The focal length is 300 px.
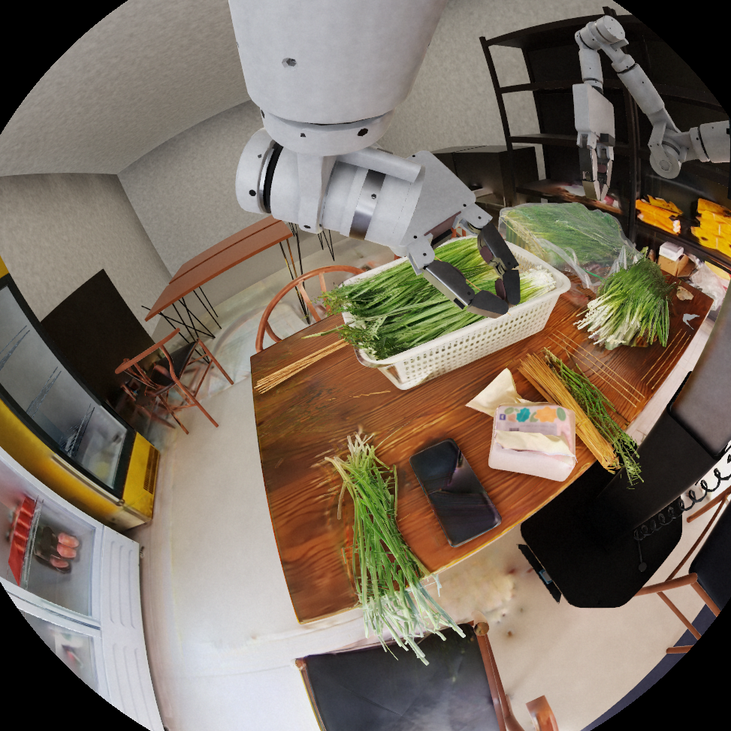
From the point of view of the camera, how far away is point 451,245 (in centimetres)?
62.0

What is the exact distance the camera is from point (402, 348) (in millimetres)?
482

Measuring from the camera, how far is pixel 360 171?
0.631 ft

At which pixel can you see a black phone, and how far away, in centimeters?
(451, 469), 41.4 centimeters

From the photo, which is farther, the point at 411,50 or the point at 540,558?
the point at 540,558

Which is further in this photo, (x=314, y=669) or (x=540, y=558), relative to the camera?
(x=540, y=558)

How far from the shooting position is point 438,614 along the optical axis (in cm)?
28.7

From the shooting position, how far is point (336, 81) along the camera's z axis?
0.266 ft

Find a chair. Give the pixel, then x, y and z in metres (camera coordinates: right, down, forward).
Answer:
[162,375], at (-1.313, 0.070, 1.623)

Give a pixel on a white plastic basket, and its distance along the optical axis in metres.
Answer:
(488, 341), 0.512 metres

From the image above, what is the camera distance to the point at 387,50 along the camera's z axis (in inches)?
2.66

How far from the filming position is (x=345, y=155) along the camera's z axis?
17.9 cm

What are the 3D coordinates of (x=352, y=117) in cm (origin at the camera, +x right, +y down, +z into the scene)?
(-0.7, -11.7, 10.7)

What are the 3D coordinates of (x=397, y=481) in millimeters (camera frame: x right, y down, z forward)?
(47, 174, 423)

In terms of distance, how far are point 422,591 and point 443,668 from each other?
1.147 feet

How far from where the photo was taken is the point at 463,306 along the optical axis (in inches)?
15.95

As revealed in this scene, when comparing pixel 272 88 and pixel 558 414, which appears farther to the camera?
pixel 558 414

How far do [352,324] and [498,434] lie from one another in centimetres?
33.1

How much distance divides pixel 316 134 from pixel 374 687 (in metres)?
0.850

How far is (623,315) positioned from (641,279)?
15.0cm

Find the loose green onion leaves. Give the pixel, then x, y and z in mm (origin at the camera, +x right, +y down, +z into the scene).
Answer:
(578, 389), at (368, 44, 425)
